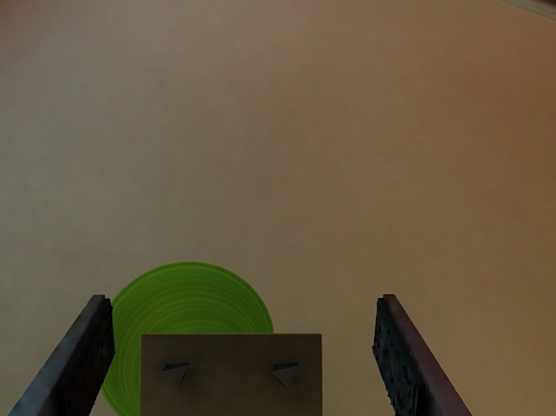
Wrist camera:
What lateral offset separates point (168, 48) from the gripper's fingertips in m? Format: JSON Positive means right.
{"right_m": -0.069}
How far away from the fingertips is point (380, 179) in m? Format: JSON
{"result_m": 0.253}
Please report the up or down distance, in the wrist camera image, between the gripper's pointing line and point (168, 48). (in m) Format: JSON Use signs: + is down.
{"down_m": -0.081}
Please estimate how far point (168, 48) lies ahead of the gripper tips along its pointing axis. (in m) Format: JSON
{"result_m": 0.332}
